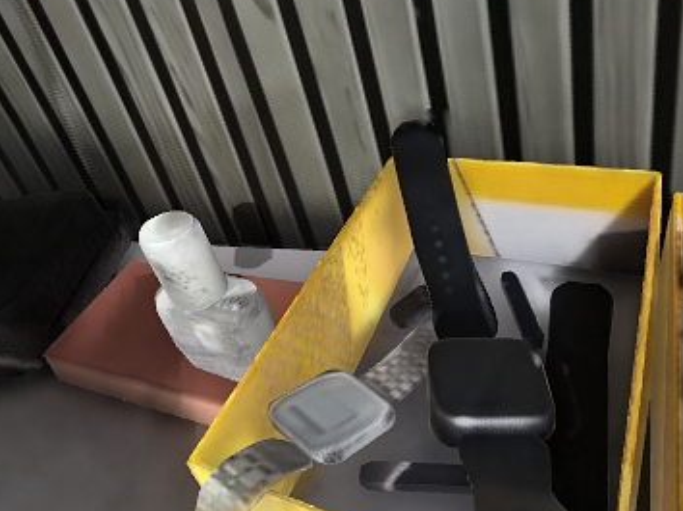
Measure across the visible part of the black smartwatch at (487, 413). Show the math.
True size ≈ 3.8 cm
Edges: (432, 434), (549, 390)
Size in the image = √((549 − 432)² + (434 − 390)²) = 125 px
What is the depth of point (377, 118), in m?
0.265
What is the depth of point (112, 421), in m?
0.247
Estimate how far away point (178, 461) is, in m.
0.225
